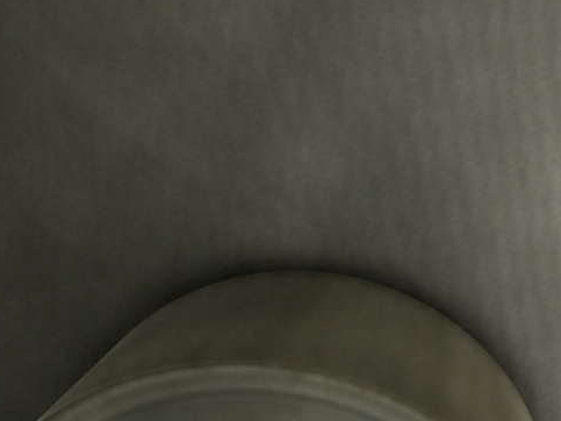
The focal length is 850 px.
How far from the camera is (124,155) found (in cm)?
18.7

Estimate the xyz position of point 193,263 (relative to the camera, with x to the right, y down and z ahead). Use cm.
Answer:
(-1.8, 1.1, 19.0)

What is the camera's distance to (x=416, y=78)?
0.560 ft

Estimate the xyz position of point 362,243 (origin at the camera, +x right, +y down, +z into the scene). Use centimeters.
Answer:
(1.8, 0.7, 18.1)

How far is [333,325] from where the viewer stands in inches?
6.01

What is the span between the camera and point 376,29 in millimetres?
170

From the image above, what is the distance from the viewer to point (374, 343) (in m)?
0.149

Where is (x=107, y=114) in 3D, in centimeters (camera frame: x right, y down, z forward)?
(-3.4, -1.9, 18.6)

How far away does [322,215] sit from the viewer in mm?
181

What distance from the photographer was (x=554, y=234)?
17.2 centimetres

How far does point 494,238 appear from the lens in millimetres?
175

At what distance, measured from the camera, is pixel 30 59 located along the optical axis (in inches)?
7.33
